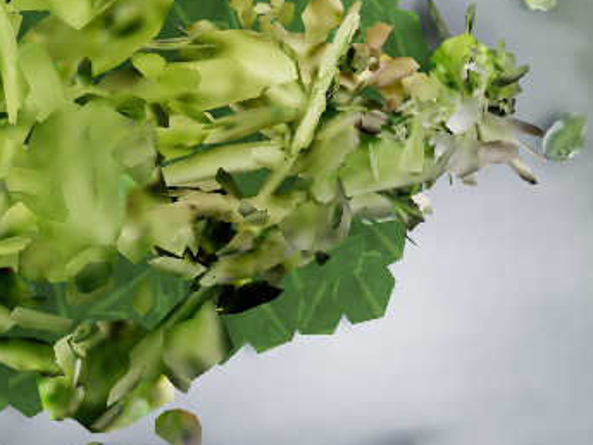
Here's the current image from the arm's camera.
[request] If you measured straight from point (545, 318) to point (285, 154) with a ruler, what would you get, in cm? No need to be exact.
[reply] 16cm
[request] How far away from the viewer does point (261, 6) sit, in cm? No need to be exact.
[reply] 23cm
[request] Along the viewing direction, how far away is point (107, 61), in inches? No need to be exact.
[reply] 8in
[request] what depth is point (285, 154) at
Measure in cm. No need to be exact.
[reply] 21cm
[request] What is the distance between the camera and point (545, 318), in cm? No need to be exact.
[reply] 33cm
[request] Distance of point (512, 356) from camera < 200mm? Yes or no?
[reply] no
